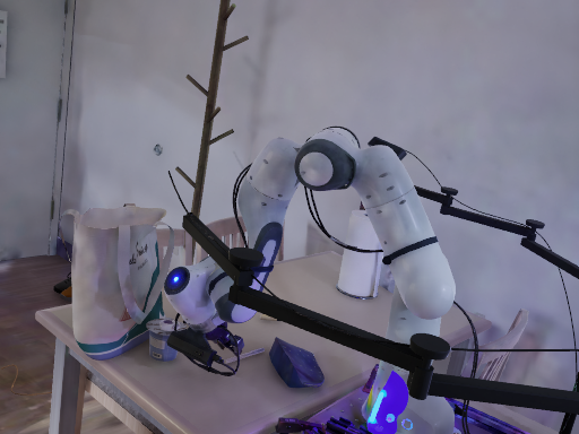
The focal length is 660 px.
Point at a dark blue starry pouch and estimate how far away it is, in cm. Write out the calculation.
Pixel: (287, 364)
Edge pixels: (270, 356), (324, 379)
Apparent span = √((324 − 270)² + (379 − 356)²) = 59 px
Actual span ≈ 16.4 cm
Distance from the camera = focal length × actual span / apparent span = 660 × 16.4 / 59 = 183.5 cm
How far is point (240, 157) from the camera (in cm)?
312.7
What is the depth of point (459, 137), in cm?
239.1
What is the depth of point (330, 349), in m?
1.931
